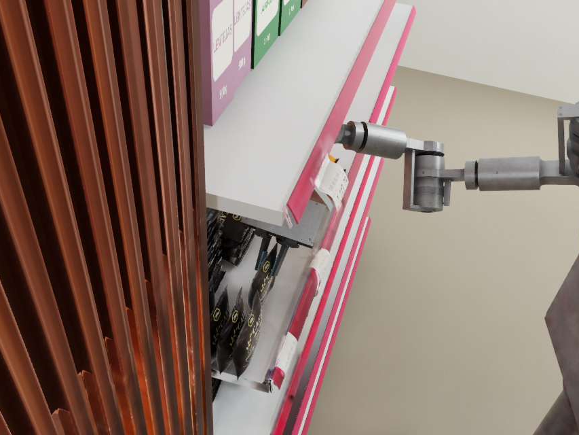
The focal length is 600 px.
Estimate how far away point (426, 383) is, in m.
2.633
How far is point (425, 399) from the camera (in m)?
2.570
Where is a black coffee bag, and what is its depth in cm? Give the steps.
Pixel: (227, 352)
Endpoints: (218, 369), (242, 296)
Apparent span = sqrt((242 - 218)**2 + (369 - 296)**2) = 77 px
True span ~ 13.5 cm
Depth = focal length * true span / apparent span = 600 * 13.5 / 77 = 105.2 cm
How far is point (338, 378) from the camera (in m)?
2.604
